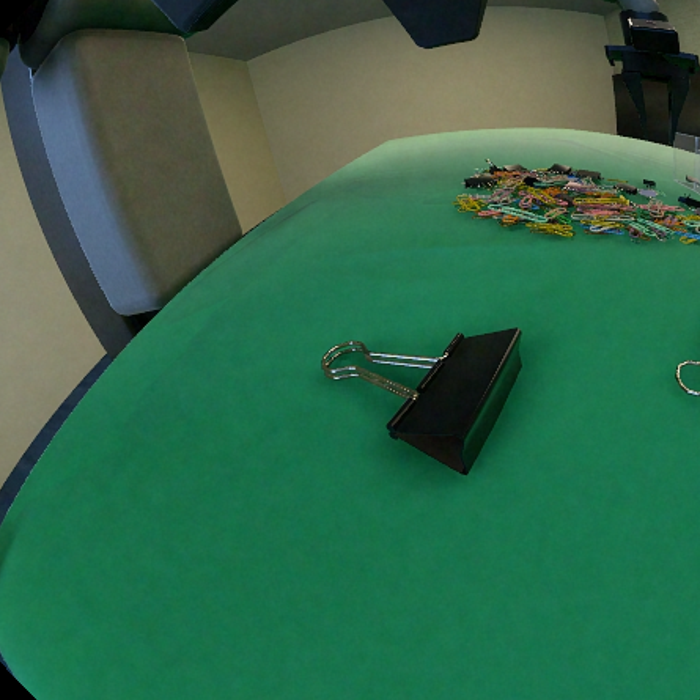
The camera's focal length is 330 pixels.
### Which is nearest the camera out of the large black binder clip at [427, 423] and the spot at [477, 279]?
The large black binder clip at [427, 423].

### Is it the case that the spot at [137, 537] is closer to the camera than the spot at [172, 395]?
Yes.

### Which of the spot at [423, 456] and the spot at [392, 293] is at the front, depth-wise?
The spot at [423, 456].

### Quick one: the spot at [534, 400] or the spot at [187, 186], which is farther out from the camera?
The spot at [187, 186].

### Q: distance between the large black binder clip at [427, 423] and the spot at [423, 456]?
0.4 inches.

